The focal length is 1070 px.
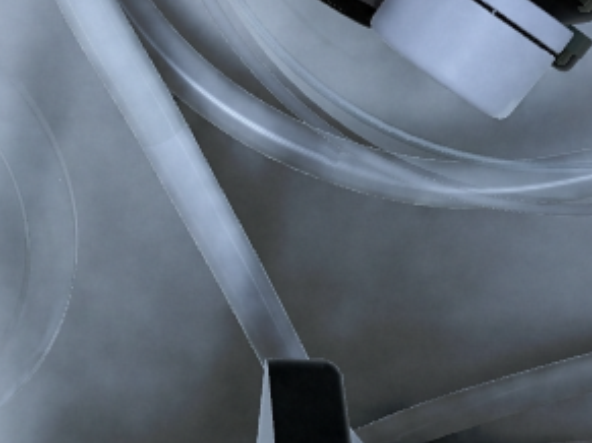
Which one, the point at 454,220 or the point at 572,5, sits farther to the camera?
the point at 454,220

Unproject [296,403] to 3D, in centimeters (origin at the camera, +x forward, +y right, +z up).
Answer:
(9.7, 0.0, -1.6)

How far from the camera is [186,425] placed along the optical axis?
0.791 ft

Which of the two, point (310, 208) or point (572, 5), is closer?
point (572, 5)

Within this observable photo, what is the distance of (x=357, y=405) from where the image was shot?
0.247 meters

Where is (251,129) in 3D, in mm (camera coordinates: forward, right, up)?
(179, -7, 15)

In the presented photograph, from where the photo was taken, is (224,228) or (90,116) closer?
(224,228)

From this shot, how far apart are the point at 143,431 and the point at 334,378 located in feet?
0.488

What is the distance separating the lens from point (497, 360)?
0.248 metres

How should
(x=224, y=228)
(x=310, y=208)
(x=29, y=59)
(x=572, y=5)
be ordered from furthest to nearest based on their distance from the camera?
(x=310, y=208) > (x=29, y=59) > (x=224, y=228) > (x=572, y=5)

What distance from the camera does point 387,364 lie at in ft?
0.797

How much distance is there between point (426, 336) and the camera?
0.790 ft

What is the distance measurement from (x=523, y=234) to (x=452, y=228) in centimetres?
1.6

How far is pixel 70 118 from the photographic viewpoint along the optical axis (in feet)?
0.648

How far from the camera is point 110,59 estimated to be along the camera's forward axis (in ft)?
0.496

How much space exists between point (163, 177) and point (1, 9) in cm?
4.9

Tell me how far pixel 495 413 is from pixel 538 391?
0.010 m

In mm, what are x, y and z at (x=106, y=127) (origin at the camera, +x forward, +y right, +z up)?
(200, -36, 18)

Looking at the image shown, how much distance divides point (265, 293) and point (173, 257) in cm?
4.4

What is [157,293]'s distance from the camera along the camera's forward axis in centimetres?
22.2

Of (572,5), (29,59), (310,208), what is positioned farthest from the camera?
(310,208)

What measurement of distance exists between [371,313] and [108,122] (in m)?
0.073

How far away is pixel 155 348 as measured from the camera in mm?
229
